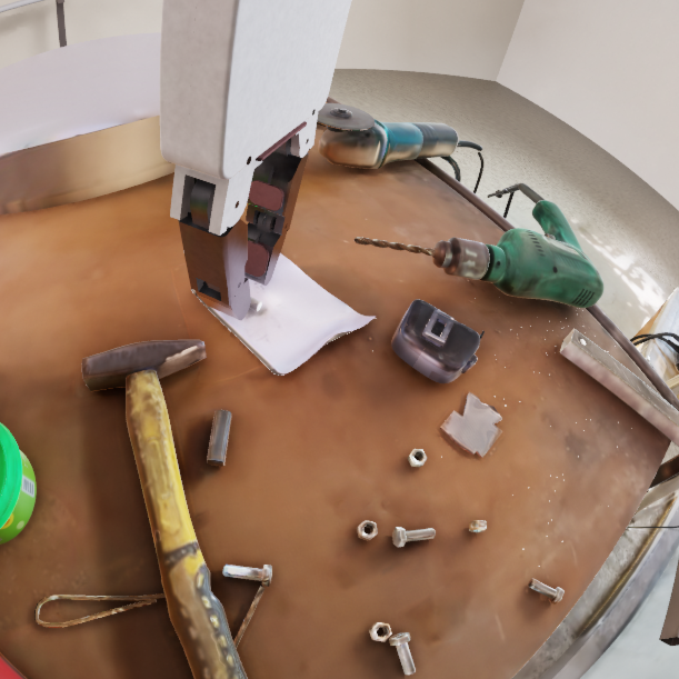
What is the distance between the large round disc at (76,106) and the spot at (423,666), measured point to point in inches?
28.5
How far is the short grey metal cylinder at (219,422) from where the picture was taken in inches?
11.2
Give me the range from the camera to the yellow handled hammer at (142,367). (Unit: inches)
11.2
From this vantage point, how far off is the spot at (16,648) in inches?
6.0
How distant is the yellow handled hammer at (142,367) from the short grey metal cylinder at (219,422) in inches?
2.9
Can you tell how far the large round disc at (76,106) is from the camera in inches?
16.3
